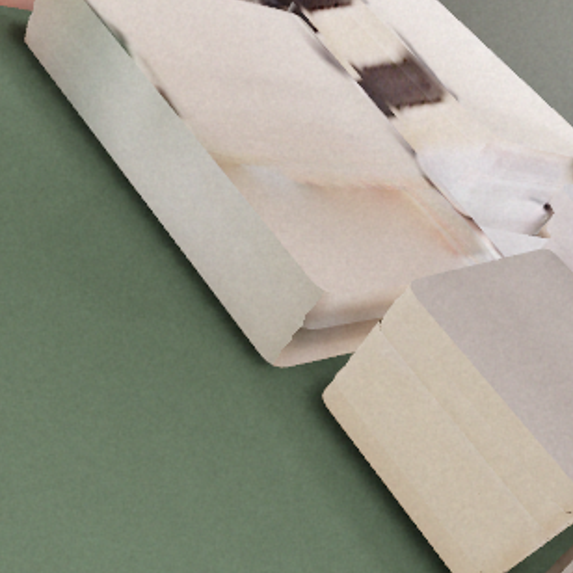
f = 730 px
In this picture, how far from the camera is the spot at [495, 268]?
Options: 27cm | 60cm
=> 27cm
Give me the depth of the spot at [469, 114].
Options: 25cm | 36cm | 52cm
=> 36cm
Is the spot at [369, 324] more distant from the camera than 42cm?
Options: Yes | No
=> No
